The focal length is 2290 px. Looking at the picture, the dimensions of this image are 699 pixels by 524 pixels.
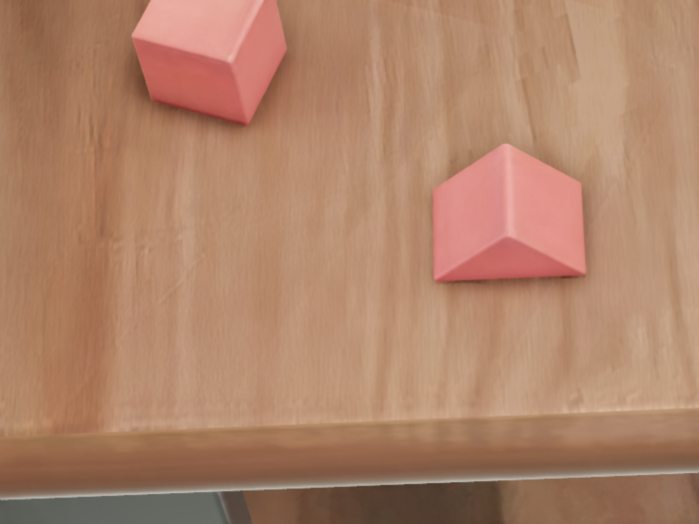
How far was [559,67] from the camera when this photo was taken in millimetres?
627

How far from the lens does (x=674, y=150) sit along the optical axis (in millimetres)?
608

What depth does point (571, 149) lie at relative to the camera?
61.2 centimetres

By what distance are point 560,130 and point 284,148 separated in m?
0.075

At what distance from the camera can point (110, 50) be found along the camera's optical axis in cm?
64.6

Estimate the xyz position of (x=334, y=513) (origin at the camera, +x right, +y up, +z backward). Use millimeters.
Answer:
(-9, -147, -1338)

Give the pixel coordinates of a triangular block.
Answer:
(481, 238)

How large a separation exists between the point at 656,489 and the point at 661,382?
76.8cm

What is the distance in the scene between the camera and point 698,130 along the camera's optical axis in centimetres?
61.1

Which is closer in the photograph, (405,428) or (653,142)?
(405,428)

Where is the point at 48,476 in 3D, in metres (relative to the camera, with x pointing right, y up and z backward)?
(-0.076, -0.054, -0.582)

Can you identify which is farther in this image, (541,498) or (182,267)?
(541,498)

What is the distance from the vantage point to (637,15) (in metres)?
0.635

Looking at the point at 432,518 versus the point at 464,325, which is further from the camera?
the point at 432,518

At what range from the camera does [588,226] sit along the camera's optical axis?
598 millimetres

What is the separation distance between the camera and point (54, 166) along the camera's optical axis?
24.64 inches

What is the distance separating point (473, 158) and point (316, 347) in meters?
0.070

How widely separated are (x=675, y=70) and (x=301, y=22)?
0.346 feet
